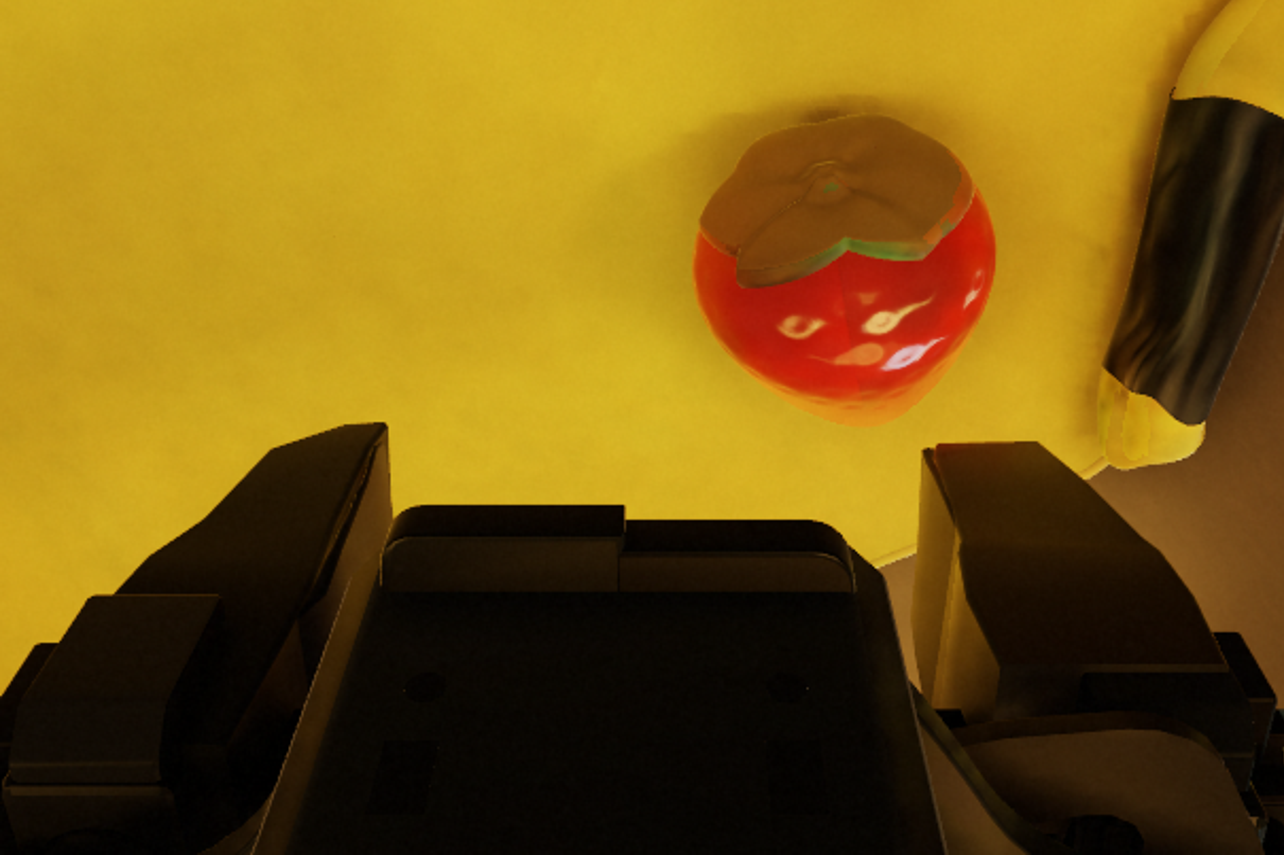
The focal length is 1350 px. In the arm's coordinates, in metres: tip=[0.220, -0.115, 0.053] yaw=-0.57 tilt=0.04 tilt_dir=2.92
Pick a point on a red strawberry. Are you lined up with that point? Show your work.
Red strawberry: pixel (869, 217)
Where the gripper would land: (679, 216)
Gap right in the picture: about 0.025 m
Gap up in the picture: about 0.014 m
Picture right, in the arm's axes = (cos(yaw), sin(yaw)) = (cos(-0.57), sin(-0.57)) = (0.842, -0.540)
Picture up, in the arm's axes = (-sin(yaw), cos(yaw)) = (0.540, 0.842)
Move = gap right * picture right + gap up * picture up = 0.025 * (0.842, -0.540) + 0.014 * (0.540, 0.842) = (0.029, -0.002) m
Target = tip + move = (0.220, -0.115) + (0.029, -0.002) = (0.249, -0.117) m
Length of the move = sqrt(0.029^2 + (-0.002)^2) = 0.029 m
Lined up (within 0.02 m)? 0.029 >= 0.02, so no
